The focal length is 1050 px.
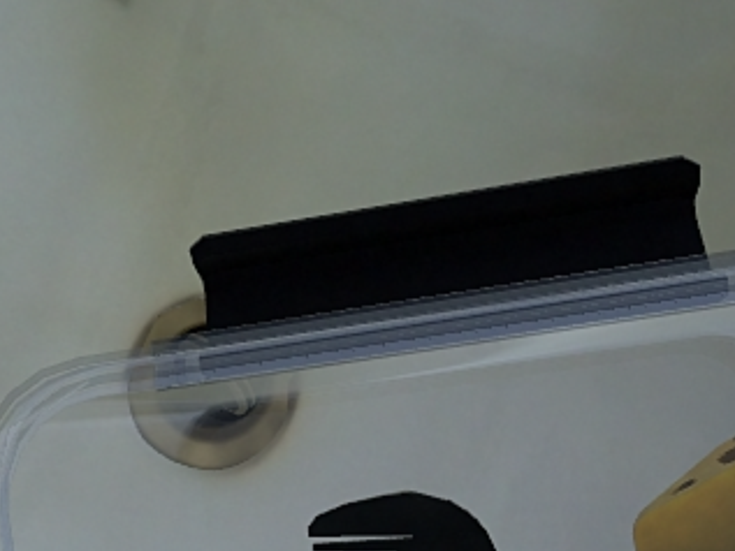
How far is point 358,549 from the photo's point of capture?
0.195 m

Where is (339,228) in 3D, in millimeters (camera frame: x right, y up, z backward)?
(-4, 6, -144)

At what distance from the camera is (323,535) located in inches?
7.67

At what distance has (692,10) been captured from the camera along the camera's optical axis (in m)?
0.349

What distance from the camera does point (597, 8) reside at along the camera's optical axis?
36.4cm

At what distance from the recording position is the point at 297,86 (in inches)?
16.19

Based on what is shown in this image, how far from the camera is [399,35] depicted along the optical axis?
400 millimetres

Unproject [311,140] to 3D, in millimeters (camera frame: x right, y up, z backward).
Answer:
(-22, 52, -412)

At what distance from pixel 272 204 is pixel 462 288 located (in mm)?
275

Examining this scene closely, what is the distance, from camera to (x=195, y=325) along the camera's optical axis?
420 mm

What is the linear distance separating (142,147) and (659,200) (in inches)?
11.52

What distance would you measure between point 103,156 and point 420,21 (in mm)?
129

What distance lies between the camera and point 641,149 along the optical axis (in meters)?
0.378

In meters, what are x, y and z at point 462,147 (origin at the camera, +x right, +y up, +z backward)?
(0.035, 0.048, -0.402)

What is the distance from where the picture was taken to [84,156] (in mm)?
391
